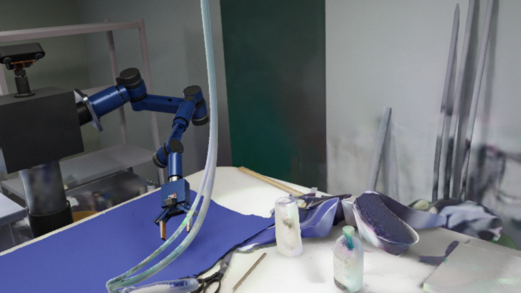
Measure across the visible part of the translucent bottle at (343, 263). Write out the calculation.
Physical size ≈ 8.0 cm
Opposite edges: (333, 263), (363, 263)
Size in the image = 363 - 333 = 30 px
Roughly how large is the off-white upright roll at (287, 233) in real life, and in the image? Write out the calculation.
Physical size ≈ 18.9 cm
Opposite edges: (284, 196), (290, 256)
Size in the image = √((290 - 284)² + (256 - 196)²) = 60 px
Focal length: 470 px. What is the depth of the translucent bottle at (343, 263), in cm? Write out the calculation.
Depth = focal length × physical size / size in the image = 470 × 8.0 / 30 = 125.3 cm
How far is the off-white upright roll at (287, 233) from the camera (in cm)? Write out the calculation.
Depth = focal length × physical size / size in the image = 470 × 18.9 / 60 = 148.1 cm
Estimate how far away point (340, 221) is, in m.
1.643
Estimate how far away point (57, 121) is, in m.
1.722
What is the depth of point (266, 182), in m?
1.994
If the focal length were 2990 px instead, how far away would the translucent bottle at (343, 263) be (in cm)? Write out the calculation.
Depth = focal length × physical size / size in the image = 2990 × 8.0 / 30 = 797.3 cm
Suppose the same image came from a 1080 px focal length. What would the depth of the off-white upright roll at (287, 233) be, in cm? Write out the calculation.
Depth = focal length × physical size / size in the image = 1080 × 18.9 / 60 = 340.2 cm
